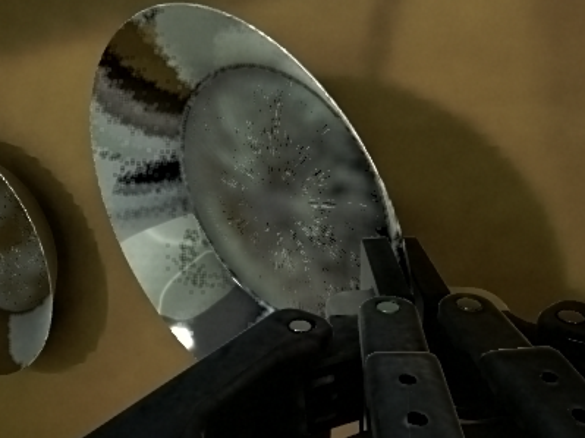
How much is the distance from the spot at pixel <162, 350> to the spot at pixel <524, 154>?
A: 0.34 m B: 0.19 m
B
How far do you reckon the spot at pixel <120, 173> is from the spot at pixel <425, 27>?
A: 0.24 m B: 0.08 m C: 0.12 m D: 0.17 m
C
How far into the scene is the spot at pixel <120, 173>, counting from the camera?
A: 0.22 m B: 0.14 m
A
